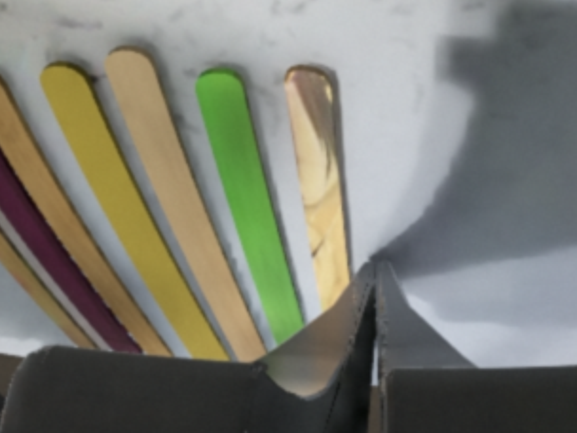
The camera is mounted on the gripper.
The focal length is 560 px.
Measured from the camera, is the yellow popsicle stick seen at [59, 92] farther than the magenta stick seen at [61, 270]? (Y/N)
N
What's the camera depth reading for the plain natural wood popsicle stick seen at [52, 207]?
Looks like 141 mm.
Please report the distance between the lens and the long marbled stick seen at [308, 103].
Roughly 103 mm from the viewpoint.
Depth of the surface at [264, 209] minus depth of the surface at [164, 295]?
Just about -39 mm.
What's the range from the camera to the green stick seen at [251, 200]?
The camera is 128 mm from the green stick seen at [251, 200].
